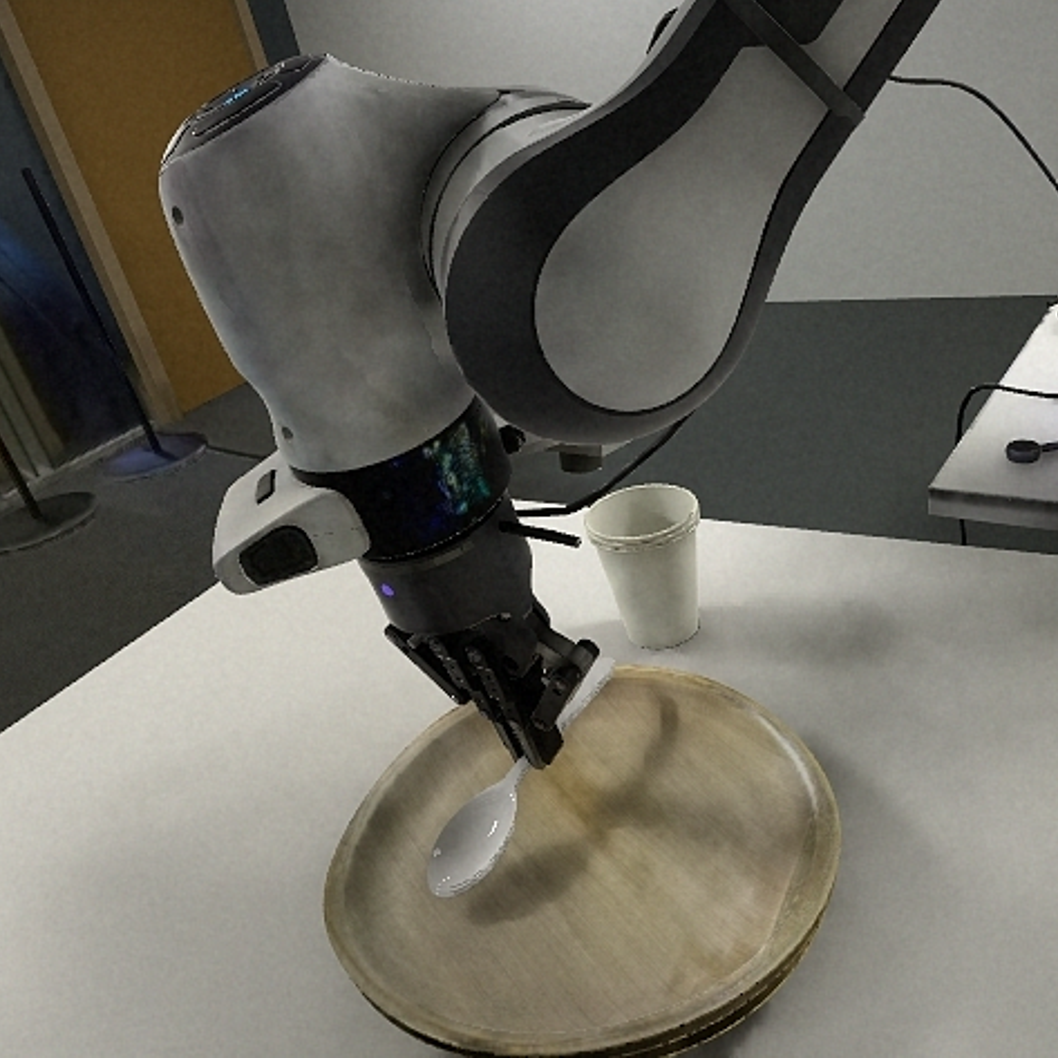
Query: Sanity check: how long is the white cup at (647, 562) really? Use inches.
Result: 4.5 in
Query: How wide do my fingers need to spread to hold the white cup at (647, 562)? Use inches.
Result: 2.6 in
Query: How far does the white plastic spoon at (448, 862) lie from the point of view of this shot? Use inches.
Result: 19.7 in
Query: Which of the light brown plate at (690, 1027) and the white cup at (647, 562) is at the greater distance from the camera?
Result: The white cup
Query: Checking: how far is the white cup at (647, 562) from the white plastic spoon at (448, 862)? Use inches.
Result: 9.1 in
